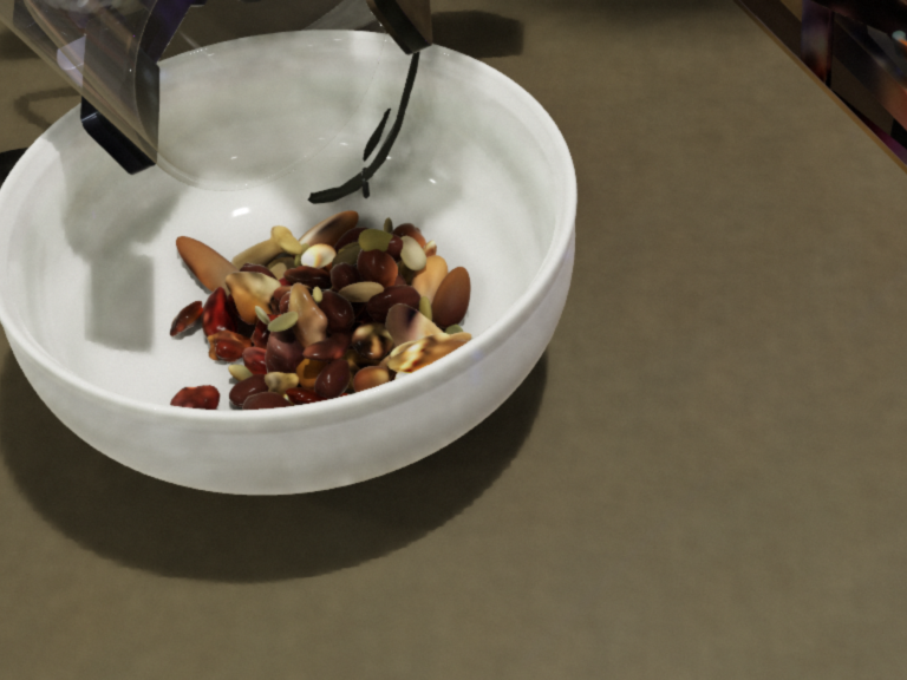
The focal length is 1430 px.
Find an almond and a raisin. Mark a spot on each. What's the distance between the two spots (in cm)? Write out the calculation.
Almond: pixel (456, 299), depth ≈ 42.1 cm
Raisin: pixel (324, 347), depth ≈ 40.7 cm
Difference across the image ≈ 4.1 cm
Depth difference = 42.1 - 40.7 = 1.4 cm
Total distance = √(difference across the image² + depth difference²) = √(4.1² + 1.4²) = 4.3 cm
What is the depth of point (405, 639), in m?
0.369
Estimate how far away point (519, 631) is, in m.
0.368
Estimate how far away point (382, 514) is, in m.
0.399
